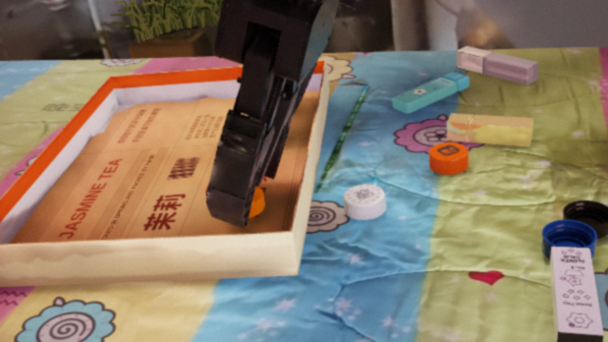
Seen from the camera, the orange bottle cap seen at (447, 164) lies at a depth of 527 millimetres.
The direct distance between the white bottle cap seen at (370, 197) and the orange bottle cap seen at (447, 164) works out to 75 millimetres.
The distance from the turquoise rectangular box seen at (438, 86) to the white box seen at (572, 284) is 306 millimetres.
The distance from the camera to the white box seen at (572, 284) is 380 millimetres.
